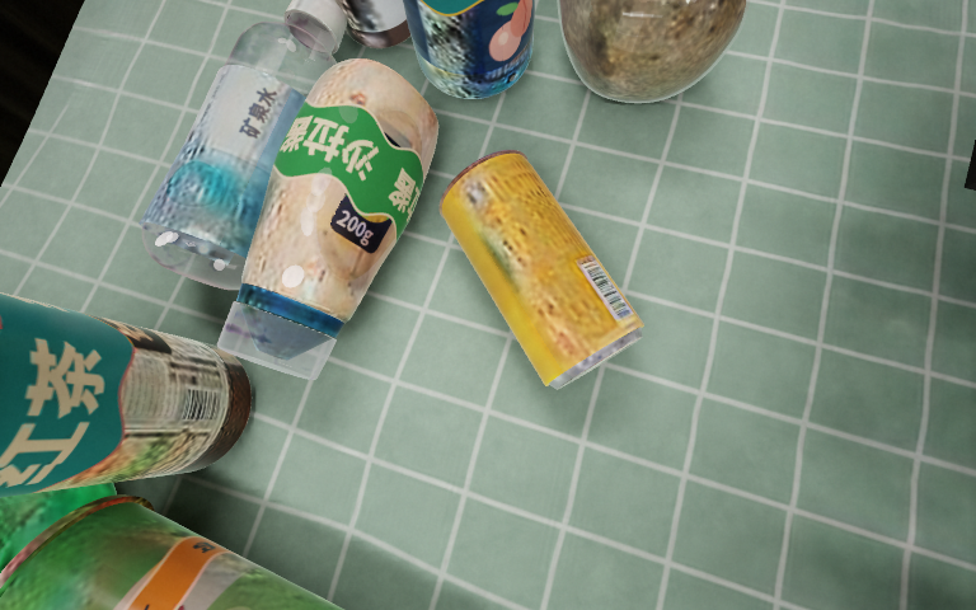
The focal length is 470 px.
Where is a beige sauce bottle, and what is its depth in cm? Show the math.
Position in the image: (331, 163)
Edges: (275, 369), (388, 67)
Size in the image = sqrt((388 - 275)^2 + (369 - 67)^2) = 322 px
Physical size ≈ 14.2 cm
Depth = focal length * physical size / size in the image = 470 * 14.2 / 322 = 20.7 cm
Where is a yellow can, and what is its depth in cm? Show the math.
Position in the image: (492, 228)
Edges: (474, 162), (600, 364)
Size in the image = sqrt((600 - 474)^2 + (364 - 162)^2) = 238 px
Physical size ≈ 10.2 cm
Depth = focal length * physical size / size in the image = 470 * 10.2 / 238 = 20.1 cm
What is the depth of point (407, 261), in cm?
25.1
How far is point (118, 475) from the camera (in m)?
0.18
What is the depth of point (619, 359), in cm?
22.9
